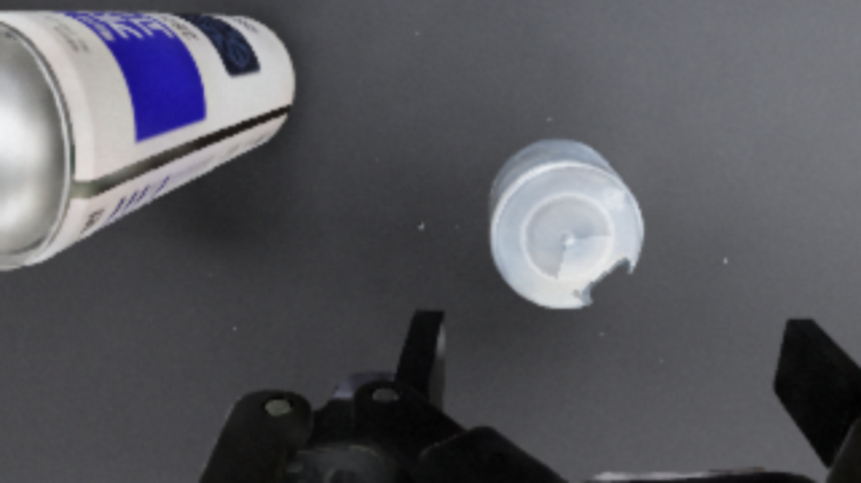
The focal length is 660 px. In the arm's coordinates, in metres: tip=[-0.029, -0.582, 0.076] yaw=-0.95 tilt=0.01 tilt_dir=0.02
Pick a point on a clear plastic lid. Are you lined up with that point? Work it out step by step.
Clear plastic lid: at (556, 226)
Where the gripper would land: (575, 238)
Offset right in the image ≈ -0.007 m
Offset up in the image ≈ 0.004 m
Image right, in the arm's axes = (cos(yaw), sin(yaw)) = (cos(-0.95), sin(-0.95)) = (0.582, -0.813)
Image up, in the arm's axes = (-sin(yaw), cos(yaw)) = (0.813, 0.582)
Move = offset right · image right + offset up · image up = -0.007 · (0.582, -0.813) + 0.004 · (0.813, 0.582) = (-0.001, 0.008) m
Target = tip + move = (-0.029, -0.582) + (-0.001, 0.008) = (-0.030, -0.574) m
Distance to move = √((-0.001)² + 0.008²) = 0.008 m
Lined up (within 0.02 m)? 0.008 < 0.02, so yes
